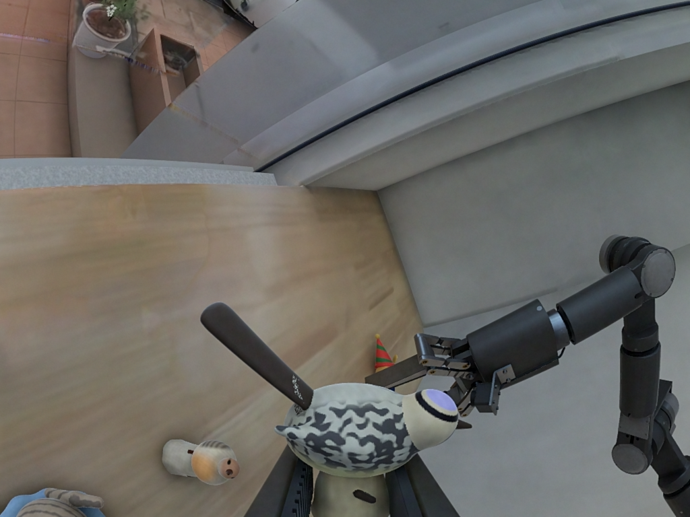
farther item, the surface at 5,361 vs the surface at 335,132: The surface at 335,132.
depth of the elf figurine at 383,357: 0.48 m.
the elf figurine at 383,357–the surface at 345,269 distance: 0.14 m.
